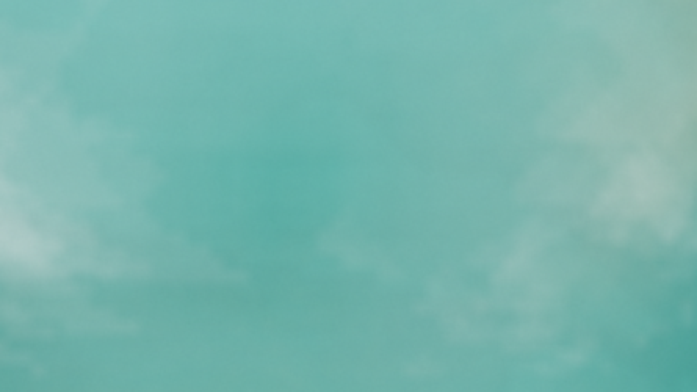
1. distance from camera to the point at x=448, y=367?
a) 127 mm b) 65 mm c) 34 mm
b) 65 mm
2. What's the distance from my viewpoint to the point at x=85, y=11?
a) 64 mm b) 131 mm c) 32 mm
a) 64 mm
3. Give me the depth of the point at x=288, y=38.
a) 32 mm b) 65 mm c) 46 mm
b) 65 mm
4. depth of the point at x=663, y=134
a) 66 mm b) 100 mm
a) 66 mm
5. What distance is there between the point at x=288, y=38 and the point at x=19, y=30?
16 mm
